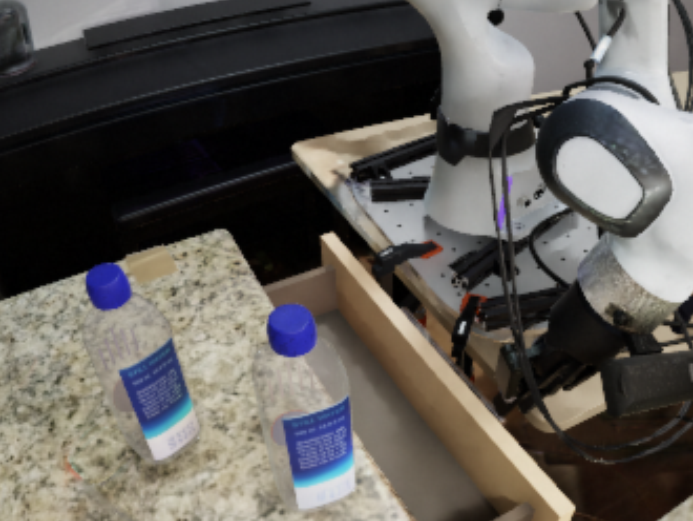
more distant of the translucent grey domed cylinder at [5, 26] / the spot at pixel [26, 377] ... The translucent grey domed cylinder at [5, 26]
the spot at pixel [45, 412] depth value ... 23 inches
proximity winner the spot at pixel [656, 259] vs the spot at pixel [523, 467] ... The spot at pixel [656, 259]
